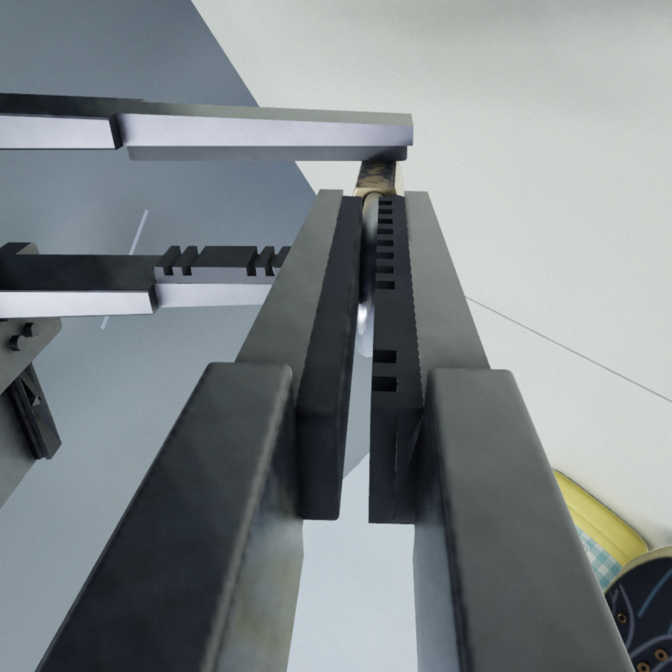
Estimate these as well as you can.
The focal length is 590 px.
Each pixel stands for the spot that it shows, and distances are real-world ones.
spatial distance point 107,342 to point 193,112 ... 112 centimeters
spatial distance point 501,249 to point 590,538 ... 39 centimeters
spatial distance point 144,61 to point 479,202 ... 135 centimeters
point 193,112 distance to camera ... 11 centimeters
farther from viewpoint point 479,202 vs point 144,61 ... point 144,61
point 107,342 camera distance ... 116 centimeters
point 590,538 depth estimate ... 62 centimeters
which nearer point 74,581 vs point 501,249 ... point 501,249
